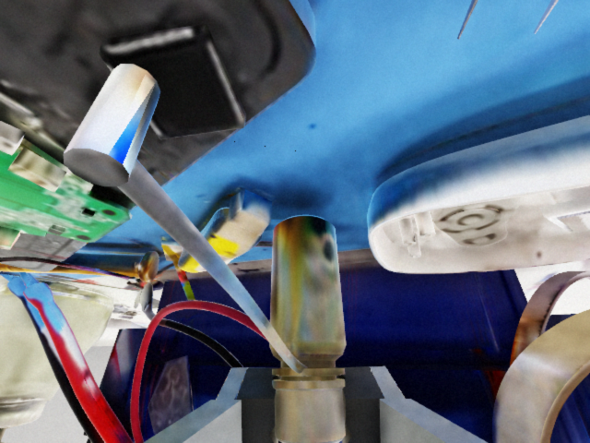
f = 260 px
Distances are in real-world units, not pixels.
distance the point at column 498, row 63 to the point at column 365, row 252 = 102 mm
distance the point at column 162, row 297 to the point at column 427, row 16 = 204 mm
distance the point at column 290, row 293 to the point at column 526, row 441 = 87 mm
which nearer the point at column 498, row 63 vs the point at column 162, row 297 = the point at column 498, row 63
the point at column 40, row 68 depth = 42 mm
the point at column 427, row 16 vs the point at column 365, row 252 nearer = the point at column 427, row 16
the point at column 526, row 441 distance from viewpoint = 81 mm
